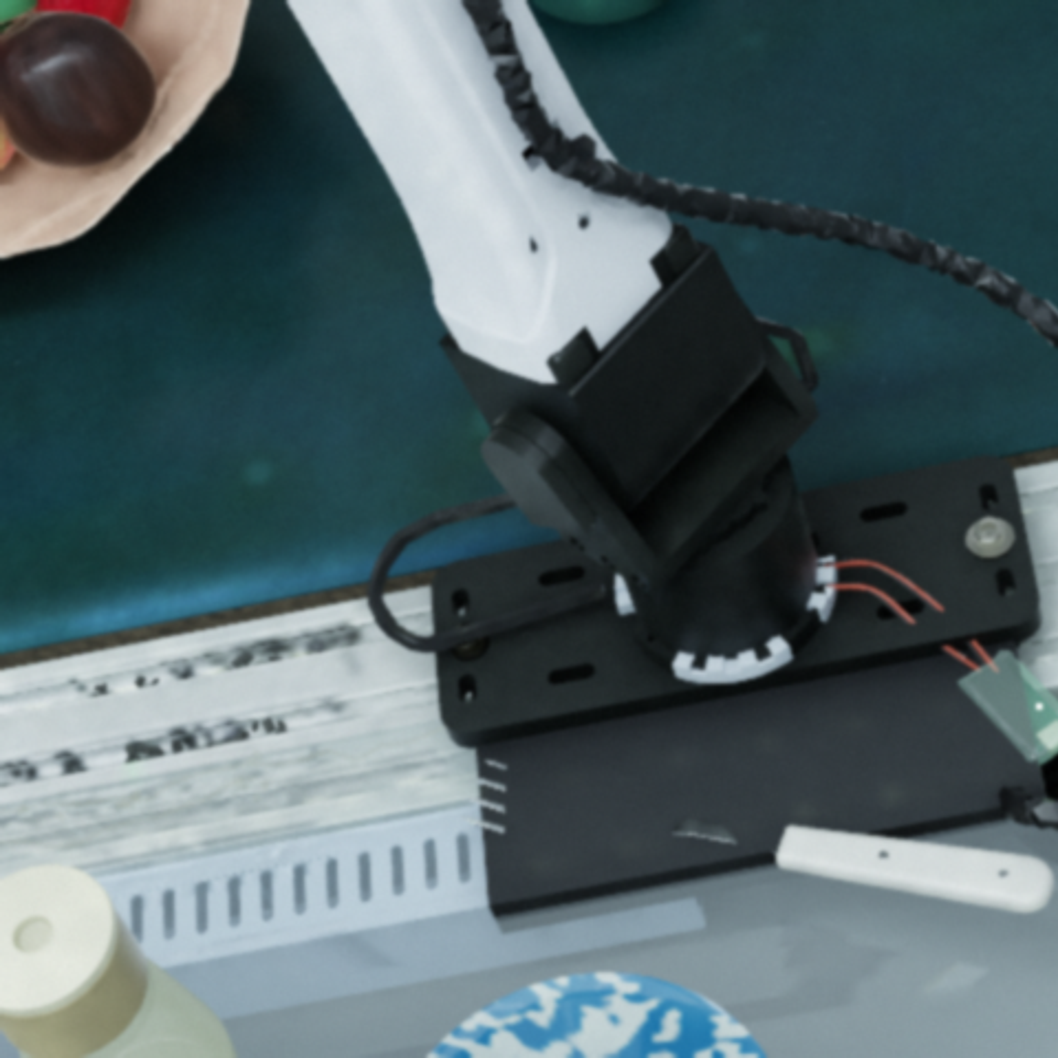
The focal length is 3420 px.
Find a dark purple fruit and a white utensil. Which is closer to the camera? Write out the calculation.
Dark purple fruit: pixel (76, 91), depth ≈ 126.6 cm
White utensil: pixel (909, 867), depth ≈ 106.6 cm
Depths: 106.6 < 126.6
Closer to the camera: white utensil
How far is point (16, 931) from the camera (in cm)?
99.0
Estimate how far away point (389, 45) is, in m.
0.933
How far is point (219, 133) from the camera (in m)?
1.324
